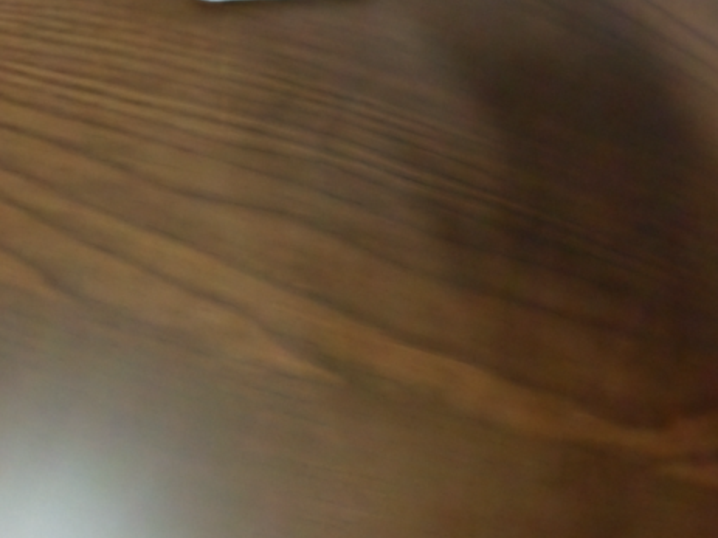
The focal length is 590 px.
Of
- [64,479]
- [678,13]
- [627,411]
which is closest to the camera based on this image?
[64,479]

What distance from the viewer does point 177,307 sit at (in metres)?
0.199

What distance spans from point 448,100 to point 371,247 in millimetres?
75

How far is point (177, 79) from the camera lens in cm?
22.2

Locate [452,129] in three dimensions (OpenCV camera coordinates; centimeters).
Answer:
(3.9, -5.7, 23.6)

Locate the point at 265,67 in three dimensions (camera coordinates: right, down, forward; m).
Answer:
(-0.036, -0.083, 0.230)

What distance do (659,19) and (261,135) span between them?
234 millimetres

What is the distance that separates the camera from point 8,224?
196 mm

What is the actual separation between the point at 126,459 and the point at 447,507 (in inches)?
4.54

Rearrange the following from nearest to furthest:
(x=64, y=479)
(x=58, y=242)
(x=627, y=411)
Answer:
1. (x=64, y=479)
2. (x=58, y=242)
3. (x=627, y=411)

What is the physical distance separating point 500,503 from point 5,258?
0.207 meters

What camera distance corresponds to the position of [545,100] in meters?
0.249

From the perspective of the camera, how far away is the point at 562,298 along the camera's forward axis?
0.225 m

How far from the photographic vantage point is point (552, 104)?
249 mm

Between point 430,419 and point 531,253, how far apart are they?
0.077 m

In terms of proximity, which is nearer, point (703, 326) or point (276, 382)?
point (276, 382)

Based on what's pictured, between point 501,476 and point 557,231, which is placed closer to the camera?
point 501,476

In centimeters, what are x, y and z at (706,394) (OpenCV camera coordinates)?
(15.7, 5.1, 22.8)

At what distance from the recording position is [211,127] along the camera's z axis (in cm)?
21.9

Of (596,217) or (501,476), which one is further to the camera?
(596,217)

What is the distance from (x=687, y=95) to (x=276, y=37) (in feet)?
0.688

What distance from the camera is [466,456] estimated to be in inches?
7.99

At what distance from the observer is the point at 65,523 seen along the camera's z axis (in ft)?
0.565
